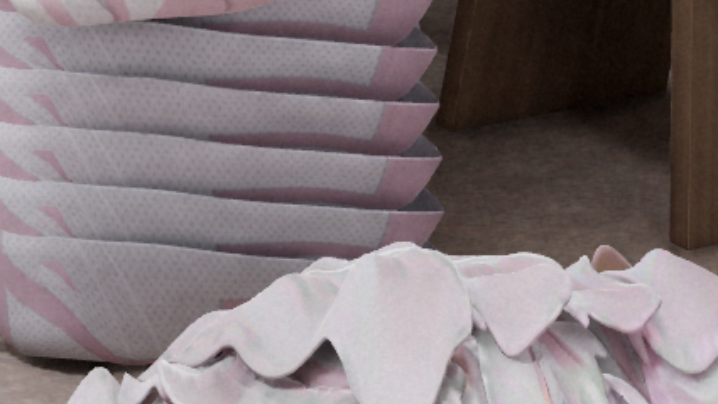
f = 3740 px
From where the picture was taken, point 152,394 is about six feet away.
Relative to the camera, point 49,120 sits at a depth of six feet.
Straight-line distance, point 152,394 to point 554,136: two feet.
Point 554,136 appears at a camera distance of eight feet.
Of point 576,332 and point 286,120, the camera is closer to point 576,332.
